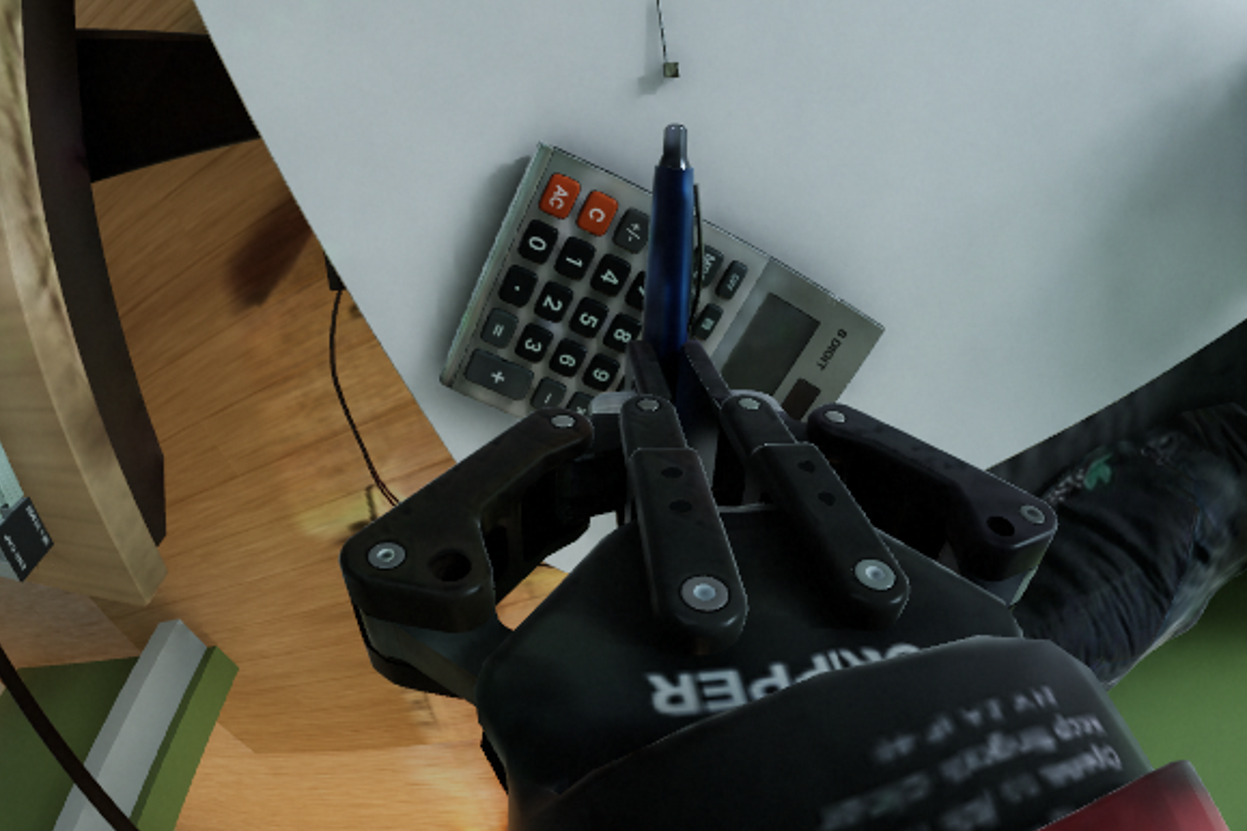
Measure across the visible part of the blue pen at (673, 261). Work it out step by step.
Physical size: about 1.5 cm
Edges: (646, 260), (704, 264)
Size in pixels = sqrt((704 - 646)^2 + (264 - 260)^2) = 58 px
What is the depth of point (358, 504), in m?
1.214
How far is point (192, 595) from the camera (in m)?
1.390
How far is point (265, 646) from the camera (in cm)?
148.0
